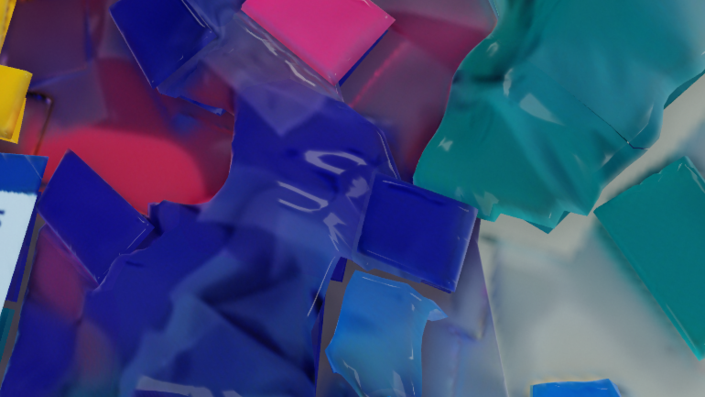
1. narrower than 94 mm, the dark blue packet at (x=395, y=235)? Yes or no?
yes
2. I'd like the distance from the camera to the dark blue packet at (x=395, y=235).
272 mm
